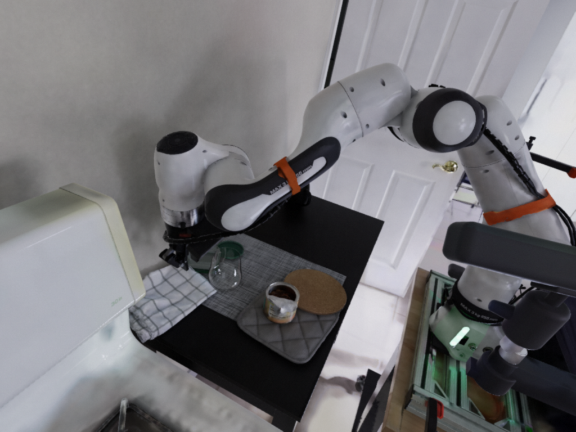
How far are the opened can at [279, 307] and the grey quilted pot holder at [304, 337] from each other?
approx. 9.9 centimeters
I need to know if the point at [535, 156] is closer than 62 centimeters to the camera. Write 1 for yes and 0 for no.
0
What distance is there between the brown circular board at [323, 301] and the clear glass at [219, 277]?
approx. 29.0 centimeters
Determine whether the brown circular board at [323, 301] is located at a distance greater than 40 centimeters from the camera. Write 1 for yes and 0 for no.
1
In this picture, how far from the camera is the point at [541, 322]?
approx. 24.9 centimeters
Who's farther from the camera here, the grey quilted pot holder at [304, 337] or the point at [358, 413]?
the point at [358, 413]
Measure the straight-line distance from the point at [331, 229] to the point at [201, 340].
approx. 65.7 centimeters
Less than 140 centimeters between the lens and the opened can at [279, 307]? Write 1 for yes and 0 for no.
1
